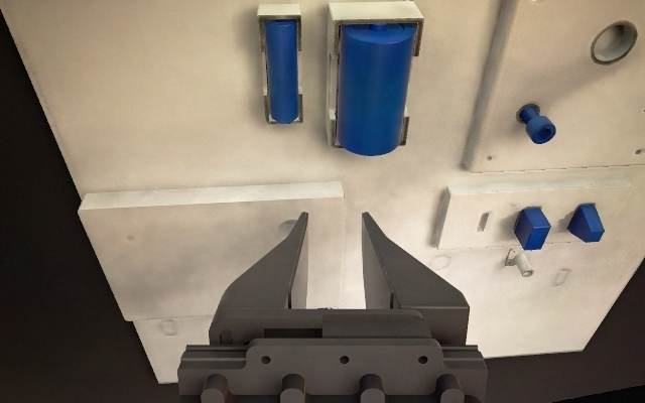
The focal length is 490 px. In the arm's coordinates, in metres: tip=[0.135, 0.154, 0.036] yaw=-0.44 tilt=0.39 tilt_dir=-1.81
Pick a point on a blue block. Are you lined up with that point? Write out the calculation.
Blue block: at (585, 217)
Where the gripper would land: (322, 136)
Offset right in the picture ≈ 0.164 m
Offset up in the picture ≈ -0.059 m
Picture right, in the arm's axes = (cos(yaw), sin(yaw)) = (cos(-0.44), sin(-0.44)) = (0.905, -0.426)
Picture up, in the arm's axes = (-sin(yaw), cos(yaw)) = (0.426, 0.905)
Move = offset right × picture right + offset up × picture up = 0.164 × (0.905, -0.426) + (-0.059) × (0.426, 0.905) = (0.123, -0.123) m
New position = tip + move = (0.135, 0.154) + (0.123, -0.123) = (0.258, 0.031) m
Length of the move = √(0.123² + (-0.123)²) = 0.174 m
Lined up (within 0.02 m)? 0.174 ≥ 0.02, so no
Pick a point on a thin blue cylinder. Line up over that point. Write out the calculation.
Thin blue cylinder: at (282, 38)
Where the gripper would land: (322, 136)
Offset right in the picture ≈ -0.018 m
Offset up in the picture ≈ 0.062 m
Picture right, in the arm's axes = (cos(yaw), sin(yaw)) = (cos(-0.44), sin(-0.44)) = (0.905, -0.426)
Picture up, in the arm's axes = (-sin(yaw), cos(yaw)) = (0.426, 0.905)
Move = offset right × picture right + offset up × picture up = -0.018 × (0.905, -0.426) + 0.062 × (0.426, 0.905) = (0.010, 0.064) m
New position = tip + move = (0.135, 0.154) + (0.010, 0.064) = (0.145, 0.218) m
Length of the move = √(0.010² + 0.064²) = 0.065 m
Lined up to begin with (within 0.02 m)? 0.065 ≥ 0.02, so no
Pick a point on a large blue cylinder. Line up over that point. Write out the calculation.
Large blue cylinder: at (381, 48)
Where the gripper would land: (322, 136)
Offset right in the picture ≈ 0.022 m
Offset up in the picture ≈ 0.064 m
Picture right, in the arm's axes = (cos(yaw), sin(yaw)) = (cos(-0.44), sin(-0.44)) = (0.905, -0.426)
Picture up, in the arm's axes = (-sin(yaw), cos(yaw)) = (0.426, 0.905)
Move = offset right × picture right + offset up × picture up = 0.022 × (0.905, -0.426) + 0.064 × (0.426, 0.905) = (0.047, 0.049) m
New position = tip + move = (0.135, 0.154) + (0.047, 0.049) = (0.182, 0.203) m
Length of the move = √(0.047² + 0.049²) = 0.068 m
Lined up to begin with (within 0.02 m)? 0.068 ≥ 0.02, so no
